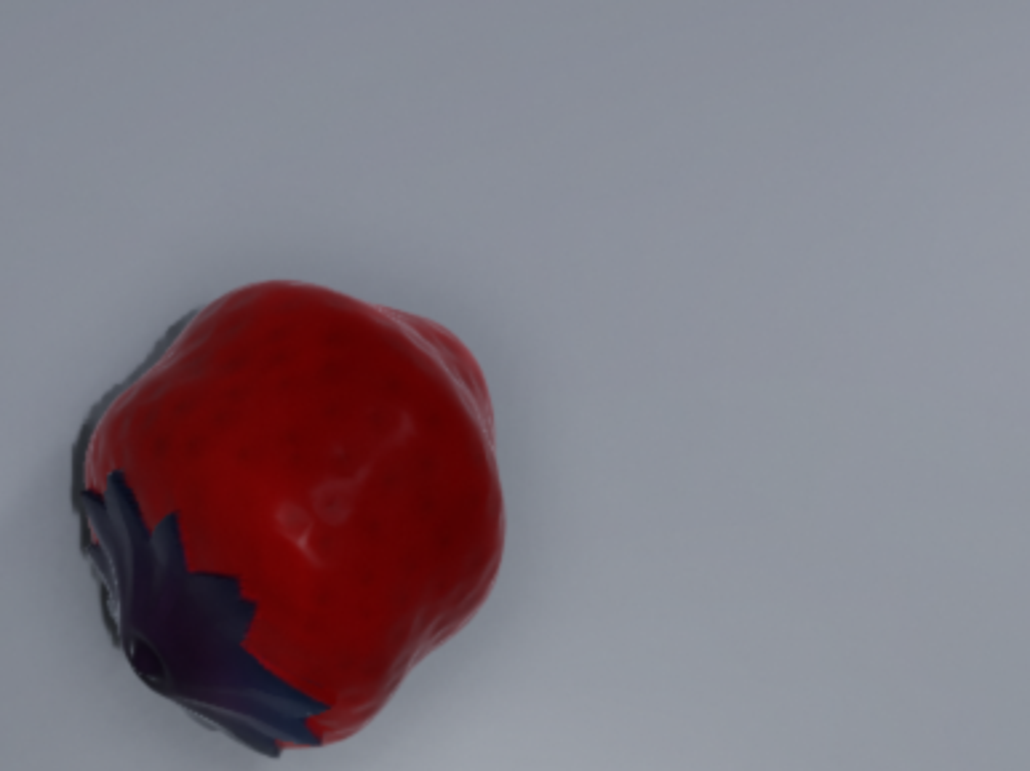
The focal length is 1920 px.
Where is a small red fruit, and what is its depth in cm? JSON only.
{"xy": [252, 548], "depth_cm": 16.8}
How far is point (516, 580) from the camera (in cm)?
21.5
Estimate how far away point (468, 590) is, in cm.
18.1
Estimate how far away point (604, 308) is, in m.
0.219
